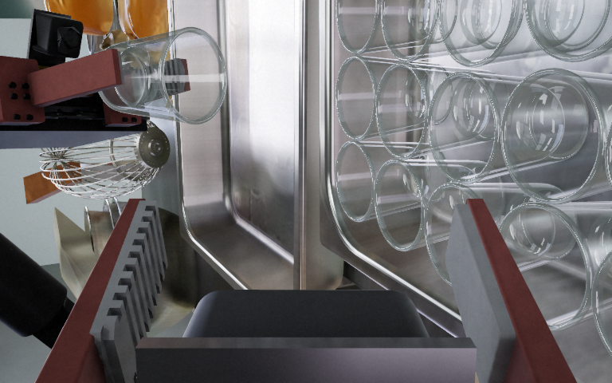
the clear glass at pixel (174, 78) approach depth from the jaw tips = 22.2 centimetres
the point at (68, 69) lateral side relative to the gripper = left
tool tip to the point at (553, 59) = 21.2 centimetres
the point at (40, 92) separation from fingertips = 26.5 centimetres
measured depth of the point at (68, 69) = 34.0 centimetres
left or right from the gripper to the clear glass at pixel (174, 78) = left
